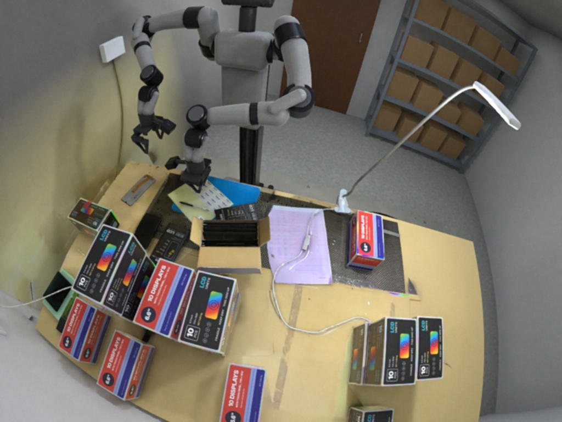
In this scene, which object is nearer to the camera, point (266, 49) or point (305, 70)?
point (305, 70)

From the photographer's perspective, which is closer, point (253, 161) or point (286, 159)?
point (253, 161)

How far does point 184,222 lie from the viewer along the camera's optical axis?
0.82 metres

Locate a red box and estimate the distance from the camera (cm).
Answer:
(130, 355), 45.9 cm

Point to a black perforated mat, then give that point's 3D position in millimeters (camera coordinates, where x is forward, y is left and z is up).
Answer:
(382, 277), at (781, -355, -234)

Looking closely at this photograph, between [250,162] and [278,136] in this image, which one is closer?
[250,162]

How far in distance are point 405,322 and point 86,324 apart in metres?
0.85

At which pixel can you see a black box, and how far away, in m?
(213,296), 0.502 m

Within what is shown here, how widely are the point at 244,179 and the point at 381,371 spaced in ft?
4.02

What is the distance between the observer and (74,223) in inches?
26.80

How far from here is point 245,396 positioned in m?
0.45

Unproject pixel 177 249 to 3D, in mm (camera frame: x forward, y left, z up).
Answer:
(746, 341, -127)

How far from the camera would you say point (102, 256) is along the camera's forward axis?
16.50 inches

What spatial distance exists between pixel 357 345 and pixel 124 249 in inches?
25.52

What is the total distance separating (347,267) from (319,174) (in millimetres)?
1430

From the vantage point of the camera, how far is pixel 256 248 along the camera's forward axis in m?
0.69

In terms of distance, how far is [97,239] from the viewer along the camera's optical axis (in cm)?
43.9

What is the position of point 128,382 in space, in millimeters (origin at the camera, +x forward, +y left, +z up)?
(414, 381, -427)

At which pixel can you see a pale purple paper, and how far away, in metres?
(311,271), 0.770 metres

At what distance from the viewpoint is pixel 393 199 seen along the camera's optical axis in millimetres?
2064

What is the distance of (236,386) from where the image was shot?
46.5 cm
